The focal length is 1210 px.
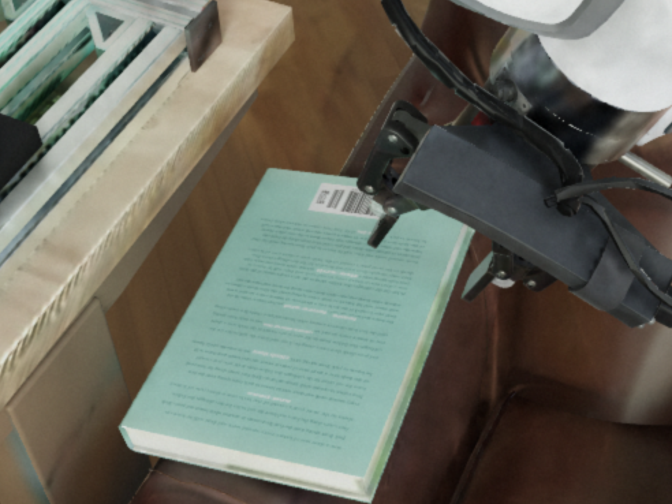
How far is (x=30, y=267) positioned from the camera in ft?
2.45

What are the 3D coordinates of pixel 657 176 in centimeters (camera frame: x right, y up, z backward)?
(17.1, 4.0, -64.1)

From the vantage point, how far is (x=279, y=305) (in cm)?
78.7

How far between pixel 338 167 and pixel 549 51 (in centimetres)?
127.7

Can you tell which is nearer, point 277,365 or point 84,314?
point 277,365

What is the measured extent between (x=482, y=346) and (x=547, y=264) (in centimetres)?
40.1

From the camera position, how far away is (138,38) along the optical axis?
32.69 inches

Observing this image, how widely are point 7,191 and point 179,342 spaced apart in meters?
0.14

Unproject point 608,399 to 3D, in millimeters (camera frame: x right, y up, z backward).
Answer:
(212, -115, -940)

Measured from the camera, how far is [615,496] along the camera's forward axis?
894 millimetres

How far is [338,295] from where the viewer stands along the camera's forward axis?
78.4 centimetres

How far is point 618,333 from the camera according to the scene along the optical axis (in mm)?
923

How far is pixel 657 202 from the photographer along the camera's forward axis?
2.901 feet

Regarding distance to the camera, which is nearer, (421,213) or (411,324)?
(411,324)

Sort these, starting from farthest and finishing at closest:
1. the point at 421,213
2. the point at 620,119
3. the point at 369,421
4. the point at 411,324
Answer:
the point at 421,213
the point at 411,324
the point at 369,421
the point at 620,119

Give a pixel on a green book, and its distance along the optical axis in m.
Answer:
(305,355), 0.753 m

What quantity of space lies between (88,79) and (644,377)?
467 mm

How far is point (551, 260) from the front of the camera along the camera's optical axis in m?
0.58
